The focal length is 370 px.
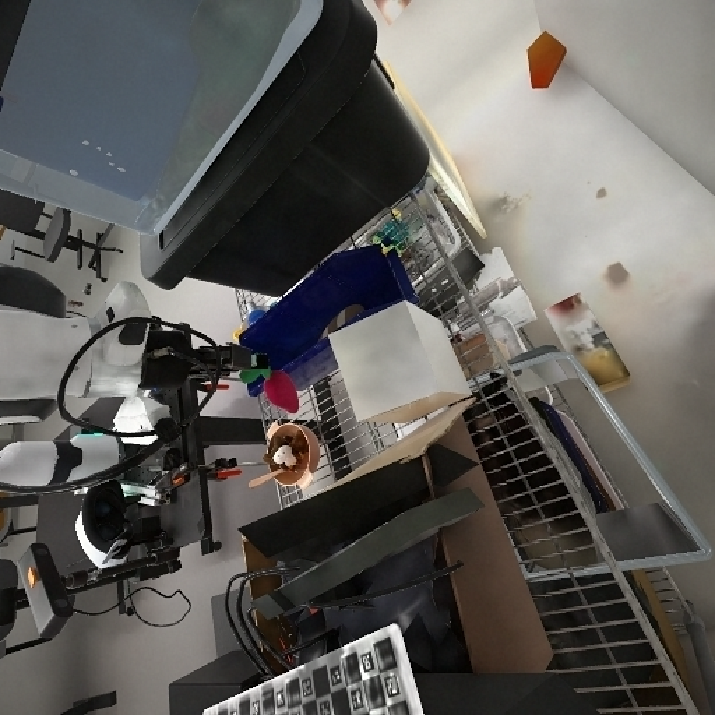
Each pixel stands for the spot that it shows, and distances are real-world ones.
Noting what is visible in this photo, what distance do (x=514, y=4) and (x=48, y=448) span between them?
7.373ft

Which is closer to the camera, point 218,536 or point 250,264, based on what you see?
point 250,264

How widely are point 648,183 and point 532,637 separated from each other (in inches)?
50.45

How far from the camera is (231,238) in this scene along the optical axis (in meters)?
0.67

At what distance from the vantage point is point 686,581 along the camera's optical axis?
3.035 feet

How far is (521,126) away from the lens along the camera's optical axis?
1.39 m

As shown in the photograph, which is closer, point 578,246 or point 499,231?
point 578,246

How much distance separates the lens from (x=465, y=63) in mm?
1583

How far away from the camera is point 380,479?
1.311 ft

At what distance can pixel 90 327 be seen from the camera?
0.39 m

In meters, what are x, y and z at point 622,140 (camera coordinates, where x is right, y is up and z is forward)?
(0.842, 0.691, 1.178)

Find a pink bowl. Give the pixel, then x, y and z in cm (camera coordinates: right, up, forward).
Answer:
(312, 440), at (-8.7, -15.8, 70.5)

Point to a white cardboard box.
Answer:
[400, 349]

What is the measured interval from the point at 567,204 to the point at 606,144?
21.1 cm

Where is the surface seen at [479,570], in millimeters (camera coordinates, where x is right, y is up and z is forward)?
(130, -226, 393)

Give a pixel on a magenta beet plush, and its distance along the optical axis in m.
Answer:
[288,393], 0.570 m

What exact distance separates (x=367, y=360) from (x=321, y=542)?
0.772 ft

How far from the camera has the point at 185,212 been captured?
636 millimetres

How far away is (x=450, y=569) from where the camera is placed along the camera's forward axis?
320 mm

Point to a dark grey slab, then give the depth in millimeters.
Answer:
[450, 510], 358 millimeters

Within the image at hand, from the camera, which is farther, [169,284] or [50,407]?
[169,284]
